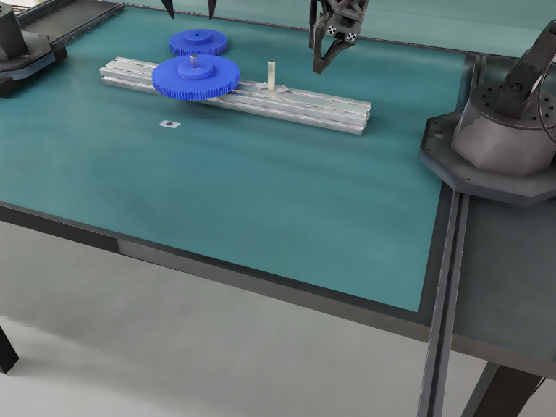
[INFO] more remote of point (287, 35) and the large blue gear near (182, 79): point (287, 35)
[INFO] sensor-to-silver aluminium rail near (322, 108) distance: 835 mm
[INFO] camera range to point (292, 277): 581 mm
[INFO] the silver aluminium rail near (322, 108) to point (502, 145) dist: 297 mm
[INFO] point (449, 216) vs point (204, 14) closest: point (449, 216)
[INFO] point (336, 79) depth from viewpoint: 967 mm
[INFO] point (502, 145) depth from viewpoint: 651 mm
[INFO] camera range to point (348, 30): 680 mm
